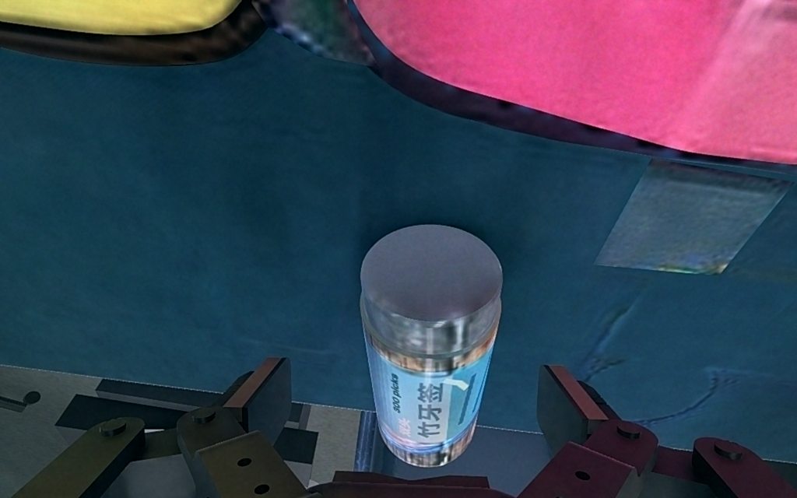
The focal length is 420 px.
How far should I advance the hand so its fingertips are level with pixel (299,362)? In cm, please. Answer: approximately 8.7 cm
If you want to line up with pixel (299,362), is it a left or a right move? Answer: left
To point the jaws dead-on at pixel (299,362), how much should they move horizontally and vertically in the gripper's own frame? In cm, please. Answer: left: 6.7 cm; down: 3.1 cm
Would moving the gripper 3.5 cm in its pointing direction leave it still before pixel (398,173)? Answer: no
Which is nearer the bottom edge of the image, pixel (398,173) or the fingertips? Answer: the fingertips
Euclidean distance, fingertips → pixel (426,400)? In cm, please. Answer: approximately 1.4 cm
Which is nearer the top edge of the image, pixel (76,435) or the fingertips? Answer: the fingertips
